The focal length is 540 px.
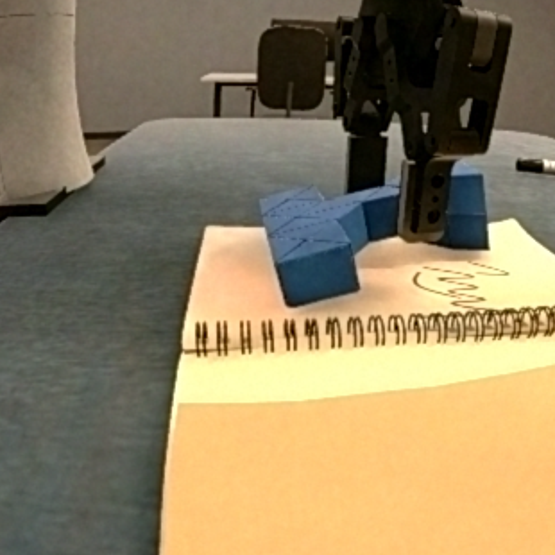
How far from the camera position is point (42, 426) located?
17.0 centimetres

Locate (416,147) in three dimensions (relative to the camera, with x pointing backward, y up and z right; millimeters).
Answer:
(-213, 54, 56)

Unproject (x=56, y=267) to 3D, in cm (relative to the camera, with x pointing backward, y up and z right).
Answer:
(-29.3, 0.4, -12.6)

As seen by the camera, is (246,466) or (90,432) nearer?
(246,466)

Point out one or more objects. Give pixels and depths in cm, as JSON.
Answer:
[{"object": "blue snake puzzle", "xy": [298, 246], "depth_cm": 23.5}]

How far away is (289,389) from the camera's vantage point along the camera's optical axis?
177 millimetres

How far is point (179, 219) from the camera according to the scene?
1.215 feet

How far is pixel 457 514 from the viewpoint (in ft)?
0.37

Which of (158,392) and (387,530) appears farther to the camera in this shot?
(158,392)

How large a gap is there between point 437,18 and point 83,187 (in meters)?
0.35

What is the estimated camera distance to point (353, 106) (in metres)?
0.27

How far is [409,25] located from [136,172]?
1.132 ft

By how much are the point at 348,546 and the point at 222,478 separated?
0.04m

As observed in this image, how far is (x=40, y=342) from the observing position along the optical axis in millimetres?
220

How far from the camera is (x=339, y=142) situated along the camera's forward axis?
665 millimetres

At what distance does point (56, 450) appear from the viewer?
0.16m
